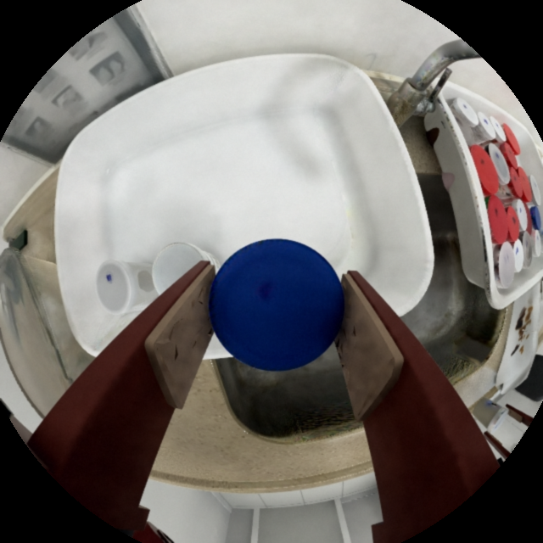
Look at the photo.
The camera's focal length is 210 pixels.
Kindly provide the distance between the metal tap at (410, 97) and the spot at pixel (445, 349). 39.2 cm
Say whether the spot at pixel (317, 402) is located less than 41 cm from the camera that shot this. yes
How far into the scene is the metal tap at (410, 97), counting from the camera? 10.5 cm
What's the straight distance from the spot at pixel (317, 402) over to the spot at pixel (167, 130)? 40.2 cm
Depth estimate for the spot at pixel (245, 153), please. 17.4 cm
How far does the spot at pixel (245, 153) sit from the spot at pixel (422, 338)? 39.5 cm
